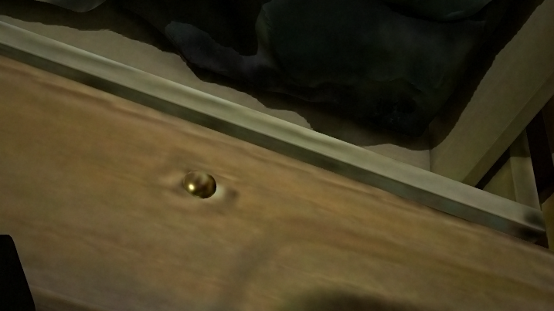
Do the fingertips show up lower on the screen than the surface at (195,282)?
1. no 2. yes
1
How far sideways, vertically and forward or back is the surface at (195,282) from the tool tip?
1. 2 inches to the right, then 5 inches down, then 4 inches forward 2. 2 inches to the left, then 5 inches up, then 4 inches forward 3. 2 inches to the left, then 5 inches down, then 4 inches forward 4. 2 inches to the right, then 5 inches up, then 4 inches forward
3
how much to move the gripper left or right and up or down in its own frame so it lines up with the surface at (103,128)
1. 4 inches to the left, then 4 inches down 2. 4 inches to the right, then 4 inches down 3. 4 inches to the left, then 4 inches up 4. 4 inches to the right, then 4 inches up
1
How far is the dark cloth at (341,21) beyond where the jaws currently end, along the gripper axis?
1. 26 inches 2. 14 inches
2
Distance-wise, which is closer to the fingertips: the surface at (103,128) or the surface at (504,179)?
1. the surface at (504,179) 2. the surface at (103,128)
2
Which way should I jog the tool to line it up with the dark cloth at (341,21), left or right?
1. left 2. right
2
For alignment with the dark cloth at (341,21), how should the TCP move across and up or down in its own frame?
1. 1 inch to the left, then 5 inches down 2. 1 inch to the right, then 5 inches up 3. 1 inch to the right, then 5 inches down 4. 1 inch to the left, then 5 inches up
3
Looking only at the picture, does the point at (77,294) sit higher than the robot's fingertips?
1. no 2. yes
1
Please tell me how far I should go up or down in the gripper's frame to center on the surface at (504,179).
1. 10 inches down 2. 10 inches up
1
